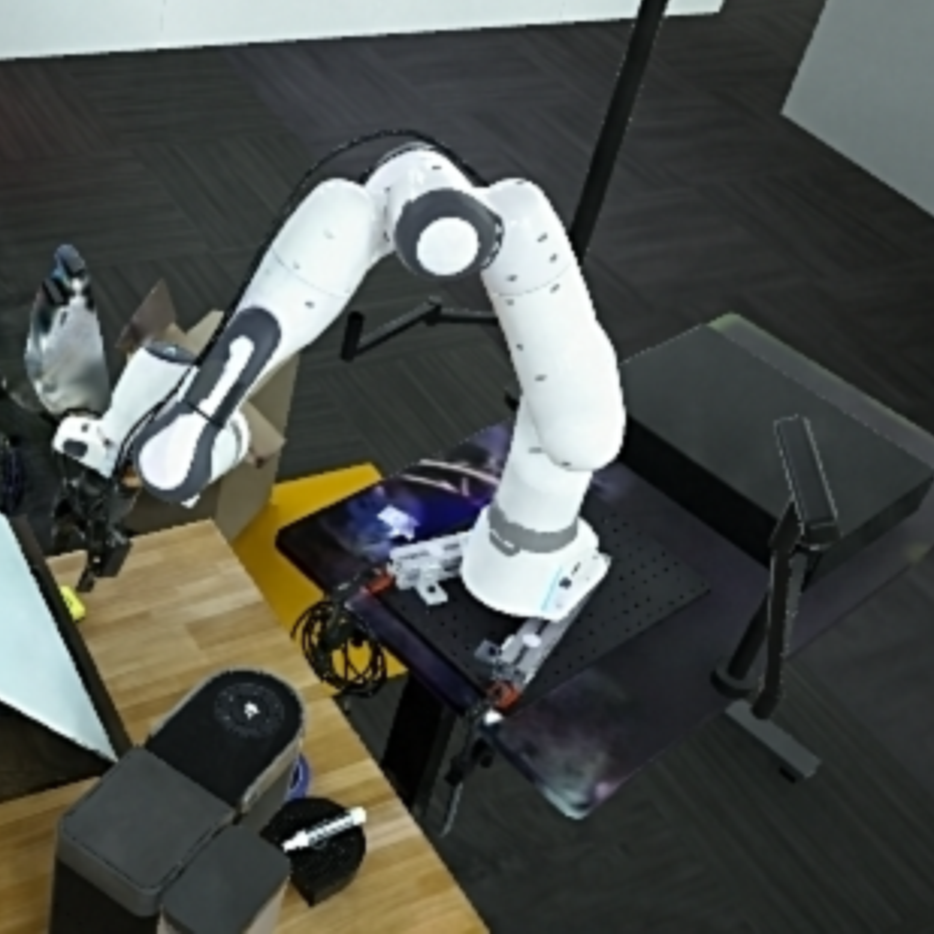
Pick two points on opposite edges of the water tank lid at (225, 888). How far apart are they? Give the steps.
Actual span ~ 7.7 cm
Edges: (195, 861), (257, 918)
Span in pixels = sqrt((257 - 195)**2 + (918 - 861)**2) = 84 px
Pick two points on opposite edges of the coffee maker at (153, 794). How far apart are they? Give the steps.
Actual span ~ 12.4 cm
Edges: (119, 758), (205, 847)
Span in pixels = sqrt((205 - 119)**2 + (847 - 758)**2) = 124 px
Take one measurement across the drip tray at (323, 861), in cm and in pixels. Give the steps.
Actual span ~ 8.1 cm
Edges: (300, 870), (362, 848)
Span in pixels = sqrt((362 - 300)**2 + (870 - 848)**2) = 66 px
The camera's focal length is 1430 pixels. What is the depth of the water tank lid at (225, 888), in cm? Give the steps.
Distance from the camera = focal length * actual span / span in pixels = 1430 * 7.7 / 84 = 131.1 cm
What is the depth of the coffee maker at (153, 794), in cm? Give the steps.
Distance from the camera = focal length * actual span / span in pixels = 1430 * 12.4 / 124 = 143.0 cm
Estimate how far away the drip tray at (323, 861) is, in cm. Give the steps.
Distance from the camera = focal length * actual span / span in pixels = 1430 * 8.1 / 66 = 175.5 cm
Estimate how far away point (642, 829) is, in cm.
275.0
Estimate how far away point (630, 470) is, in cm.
235.3
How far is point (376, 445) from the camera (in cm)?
353.1
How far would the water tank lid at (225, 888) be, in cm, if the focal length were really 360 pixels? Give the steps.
Distance from the camera = focal length * actual span / span in pixels = 360 * 7.7 / 84 = 33.0 cm
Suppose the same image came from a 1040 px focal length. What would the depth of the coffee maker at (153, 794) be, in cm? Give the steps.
Distance from the camera = focal length * actual span / span in pixels = 1040 * 12.4 / 124 = 104.0 cm
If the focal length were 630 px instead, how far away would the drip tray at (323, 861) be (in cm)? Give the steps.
Distance from the camera = focal length * actual span / span in pixels = 630 * 8.1 / 66 = 77.3 cm
